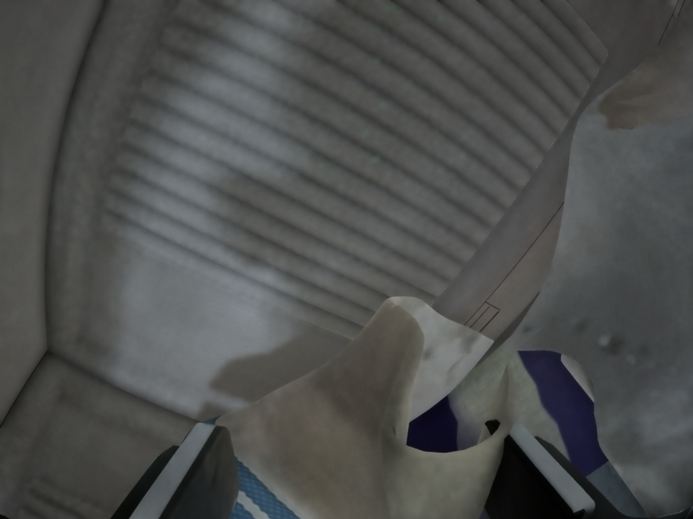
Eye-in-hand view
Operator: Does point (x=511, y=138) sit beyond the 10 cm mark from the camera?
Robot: yep
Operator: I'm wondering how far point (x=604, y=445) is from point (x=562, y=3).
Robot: I'd say 17.1 cm.
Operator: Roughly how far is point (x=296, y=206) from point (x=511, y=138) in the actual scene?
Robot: I'd say 10.1 cm.
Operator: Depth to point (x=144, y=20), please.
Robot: The depth is 9.9 cm.
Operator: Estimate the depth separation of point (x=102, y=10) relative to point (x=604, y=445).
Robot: Close to 2.7 cm.
